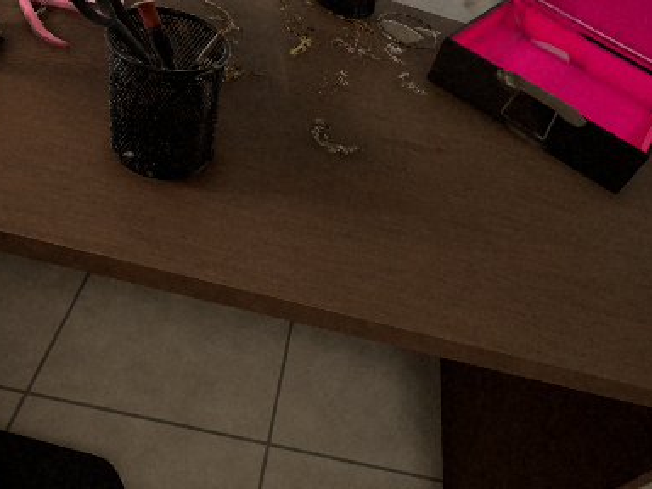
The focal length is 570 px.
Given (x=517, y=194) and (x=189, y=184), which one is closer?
(x=189, y=184)

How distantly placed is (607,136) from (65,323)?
102.6 centimetres

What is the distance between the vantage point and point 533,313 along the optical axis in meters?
0.452

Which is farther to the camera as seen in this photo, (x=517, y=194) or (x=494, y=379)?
(x=494, y=379)

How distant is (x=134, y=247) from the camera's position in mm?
400

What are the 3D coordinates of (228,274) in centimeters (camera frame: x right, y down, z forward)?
(-6.9, 2.1, 40.4)

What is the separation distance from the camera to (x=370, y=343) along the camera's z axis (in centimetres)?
129.3

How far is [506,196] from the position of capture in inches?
21.34

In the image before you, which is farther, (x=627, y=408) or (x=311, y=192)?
(x=627, y=408)

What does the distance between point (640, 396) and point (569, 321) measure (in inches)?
3.00

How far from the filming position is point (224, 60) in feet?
1.309

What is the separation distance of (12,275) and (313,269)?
994mm

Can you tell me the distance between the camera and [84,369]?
3.598 feet

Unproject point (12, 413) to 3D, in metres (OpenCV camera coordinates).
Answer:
(-0.553, 0.298, 1.015)

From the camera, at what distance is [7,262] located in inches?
47.42

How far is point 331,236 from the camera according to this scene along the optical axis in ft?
1.483

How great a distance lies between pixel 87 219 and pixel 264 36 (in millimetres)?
316

